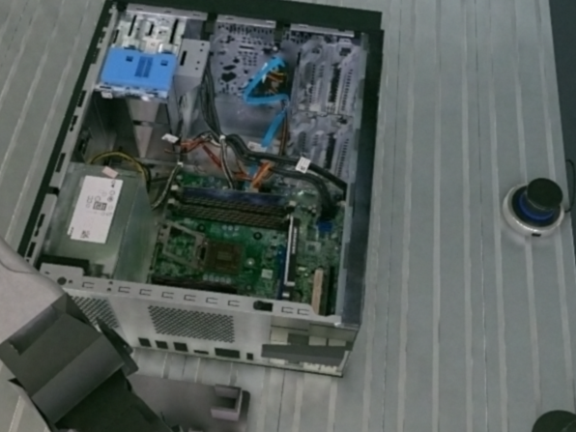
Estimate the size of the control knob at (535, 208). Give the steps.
Real span ≈ 7.4 cm
Edge pixels: (506, 219), (562, 199)
Span in the image = sqrt((562 - 506)^2 + (219 - 199)^2) = 59 px
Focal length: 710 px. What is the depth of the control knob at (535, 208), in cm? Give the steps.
Depth = focal length * real span / span in the image = 710 * 7.4 / 59 = 89.1 cm
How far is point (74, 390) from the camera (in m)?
0.514
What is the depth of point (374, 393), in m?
0.837
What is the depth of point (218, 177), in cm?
98.0
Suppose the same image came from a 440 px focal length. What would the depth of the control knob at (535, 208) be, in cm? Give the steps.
Depth = focal length * real span / span in the image = 440 * 7.4 / 59 = 55.2 cm
